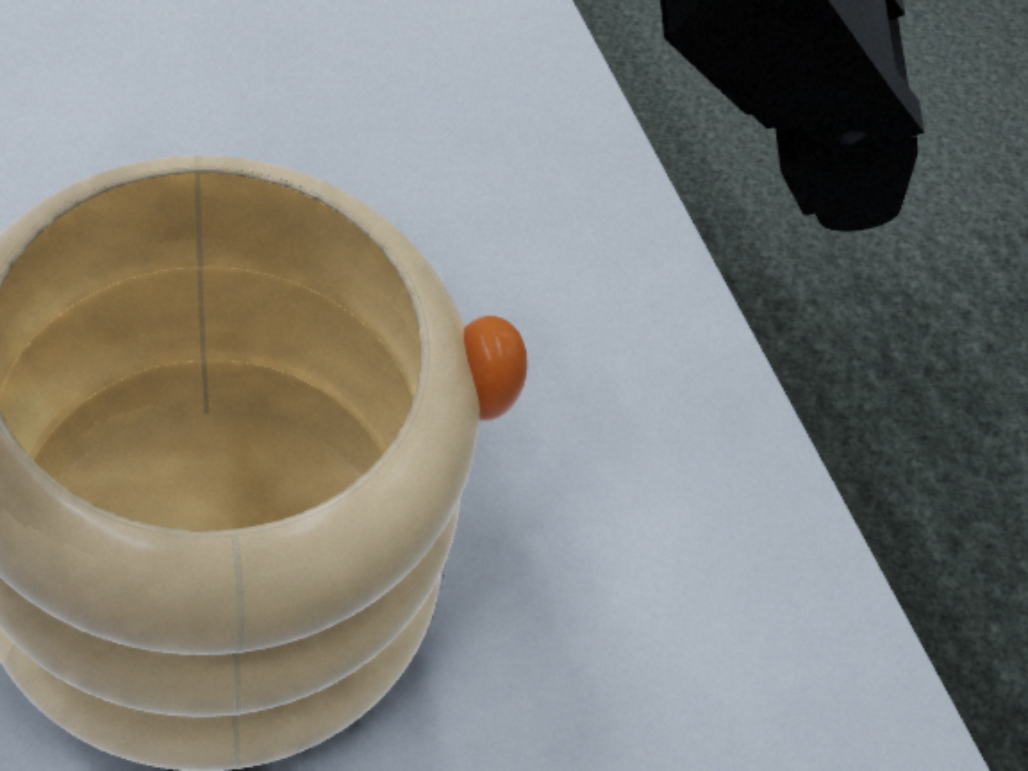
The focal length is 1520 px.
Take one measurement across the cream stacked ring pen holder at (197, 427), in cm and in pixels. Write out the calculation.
Physical size: about 12.5 cm
Opposite edges: (81, 740), (302, 173)
Apparent size = sqrt((302 - 81)^2 + (740 - 173)^2) = 609 px
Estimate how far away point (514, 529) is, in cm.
37.1
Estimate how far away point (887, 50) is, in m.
0.21
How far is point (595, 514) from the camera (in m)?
0.38
